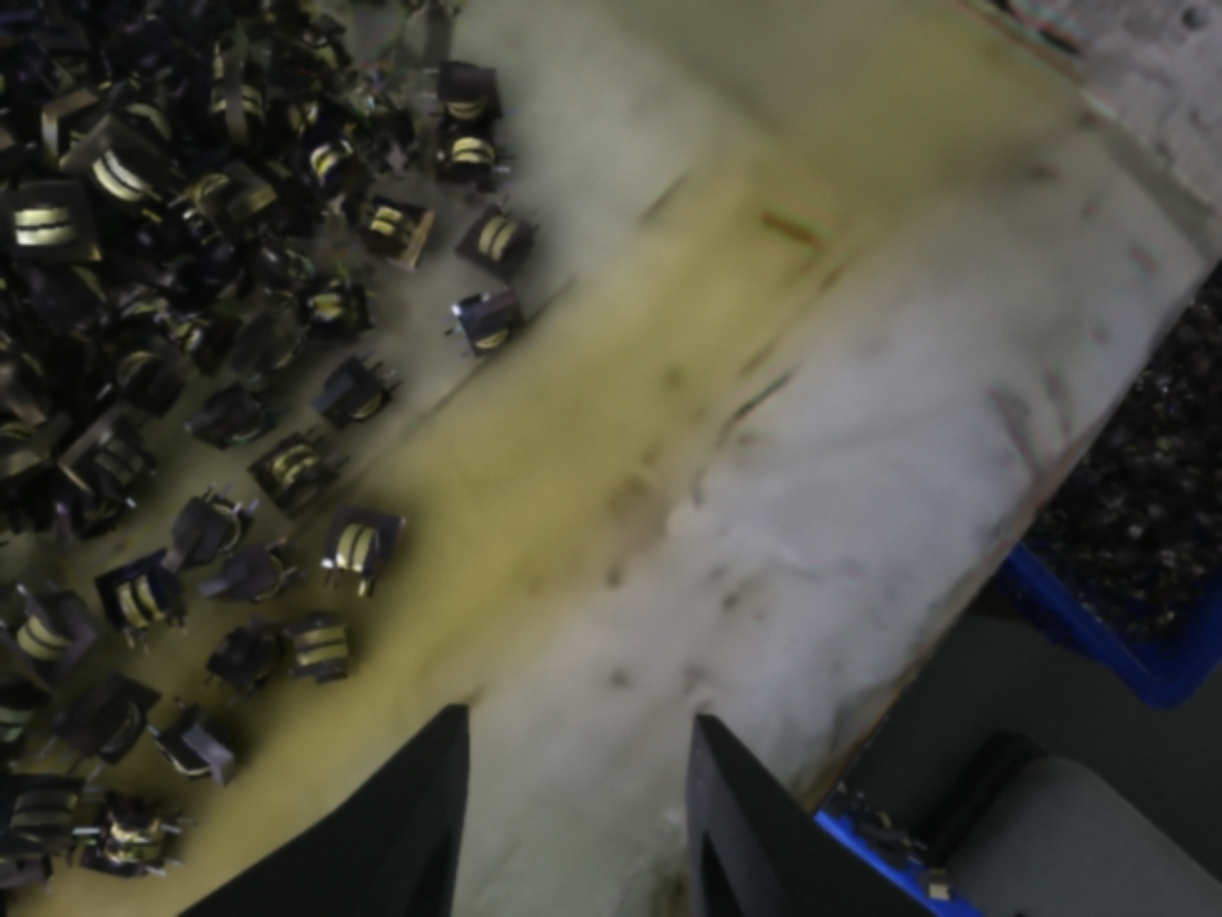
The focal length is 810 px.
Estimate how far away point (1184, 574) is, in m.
0.47
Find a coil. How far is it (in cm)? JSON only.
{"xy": [484, 329], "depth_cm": 18.5}
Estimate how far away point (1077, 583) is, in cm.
48.7
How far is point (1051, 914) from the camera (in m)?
0.66
